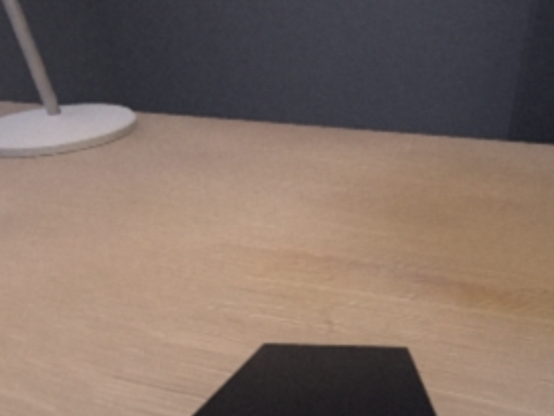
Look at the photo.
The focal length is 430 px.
**Question:** Is the spot at pixel (524,147) less than 0.3 metres out from the lens? Write 1 for yes and 0 for no.
**Answer:** 0

**Question:** The spot at pixel (337,208) from the spot at pixel (524,147), distance?
**Answer:** About 0.233 metres apart.

**Question:** Distance of the spot at pixel (49,92) from the lens?
**Answer:** About 0.542 metres.

**Question:** I'm trying to tell which is farther from the camera, the spot at pixel (55,151) or the spot at pixel (236,224).
**Answer:** Probably the spot at pixel (55,151).

**Question:** Find the distance between the spot at pixel (67,390) and the camera.
**Answer:** The depth is 0.203 metres.

**Question:** Quick check: how far is the spot at pixel (49,92) from the spot at pixel (67,390)?
**Answer:** 0.419 metres or so.

